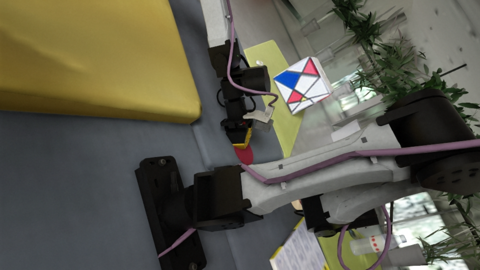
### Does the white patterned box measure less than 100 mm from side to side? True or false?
false

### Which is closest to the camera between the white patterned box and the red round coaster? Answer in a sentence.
Of the white patterned box and the red round coaster, the lower depth value goes to the red round coaster.

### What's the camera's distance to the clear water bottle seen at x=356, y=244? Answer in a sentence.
As far as I can tell, the clear water bottle seen at x=356, y=244 is 1092 mm from the camera.

